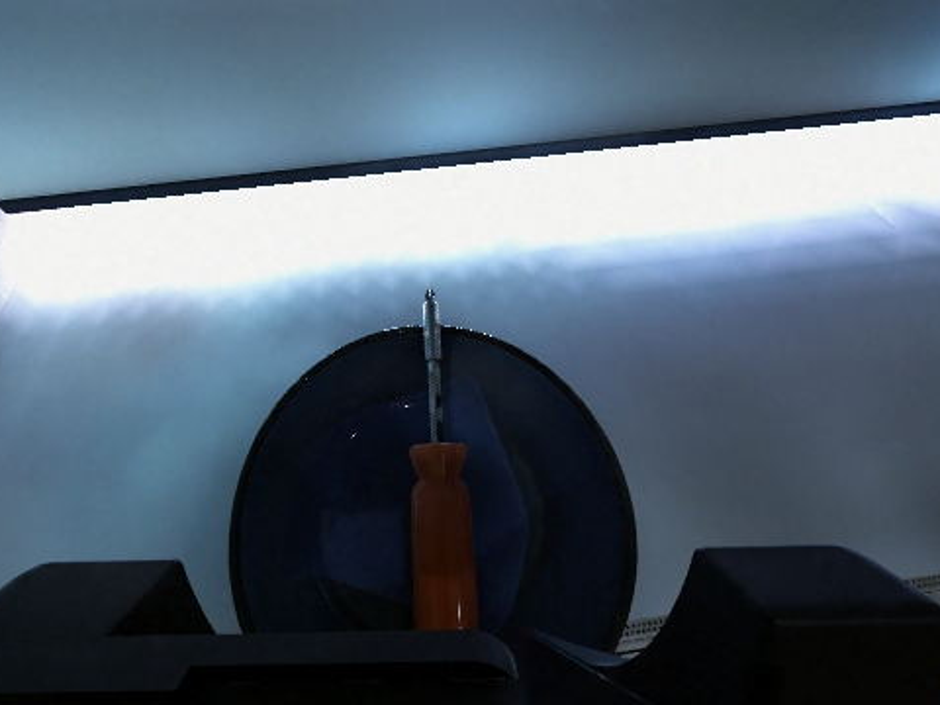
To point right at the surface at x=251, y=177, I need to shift 160 millimetres to the left and 202 millimetres up.
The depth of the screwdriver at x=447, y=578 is 176 millimetres.
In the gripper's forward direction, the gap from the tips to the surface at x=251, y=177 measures 258 millimetres.
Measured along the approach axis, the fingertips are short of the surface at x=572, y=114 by 266 millimetres.
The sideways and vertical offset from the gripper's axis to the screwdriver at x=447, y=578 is 5 millimetres to the right and 11 millimetres down.
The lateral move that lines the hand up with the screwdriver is 5 millimetres to the right.
